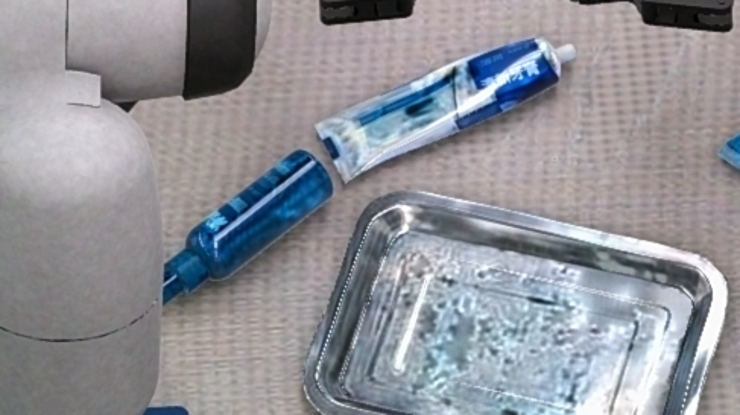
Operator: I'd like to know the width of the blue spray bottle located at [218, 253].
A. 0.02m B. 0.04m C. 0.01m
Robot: B
